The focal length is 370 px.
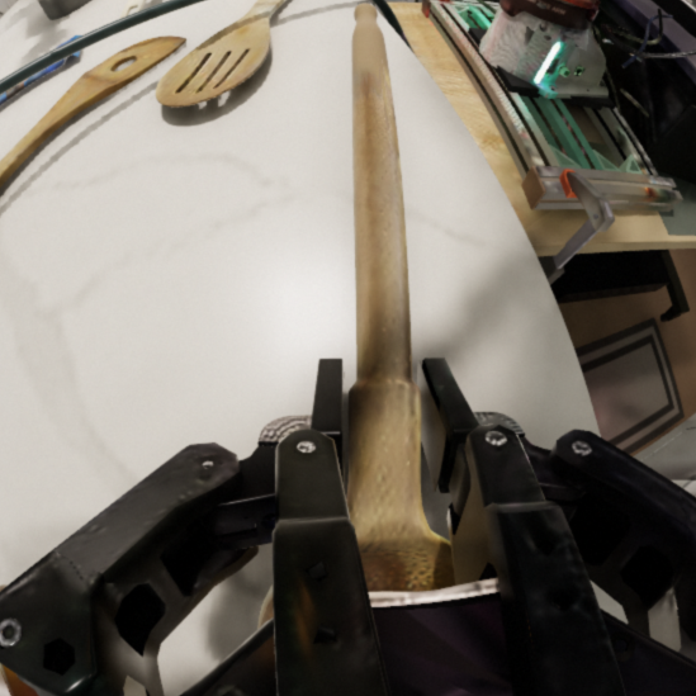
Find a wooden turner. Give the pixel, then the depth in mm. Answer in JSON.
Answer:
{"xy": [109, 83], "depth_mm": 164}

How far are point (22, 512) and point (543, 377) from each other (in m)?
0.23

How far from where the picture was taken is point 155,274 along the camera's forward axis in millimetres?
137

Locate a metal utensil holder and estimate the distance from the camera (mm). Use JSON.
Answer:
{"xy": [86, 0], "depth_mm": 228}

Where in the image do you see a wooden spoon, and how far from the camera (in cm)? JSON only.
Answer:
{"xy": [398, 555], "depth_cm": 9.4}

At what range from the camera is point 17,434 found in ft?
0.39

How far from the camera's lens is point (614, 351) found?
1.08 meters

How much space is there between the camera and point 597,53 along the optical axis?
319 mm

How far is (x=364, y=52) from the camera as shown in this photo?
0.14 meters

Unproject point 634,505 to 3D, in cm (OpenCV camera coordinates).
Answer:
(5.3, 3.0, 5.0)

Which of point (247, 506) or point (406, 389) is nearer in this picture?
point (247, 506)

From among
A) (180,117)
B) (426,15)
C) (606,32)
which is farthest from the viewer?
(426,15)

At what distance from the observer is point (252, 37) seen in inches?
6.67

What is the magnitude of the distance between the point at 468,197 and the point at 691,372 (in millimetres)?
1670

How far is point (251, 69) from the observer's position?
15.5 centimetres

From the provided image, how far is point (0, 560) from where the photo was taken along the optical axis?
10.1cm

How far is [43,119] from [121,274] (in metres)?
0.17

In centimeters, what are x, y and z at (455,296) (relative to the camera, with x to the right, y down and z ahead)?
(4.1, -2.0, 13.7)

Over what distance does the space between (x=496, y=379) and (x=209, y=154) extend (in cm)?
16.3

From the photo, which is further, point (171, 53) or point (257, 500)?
point (171, 53)
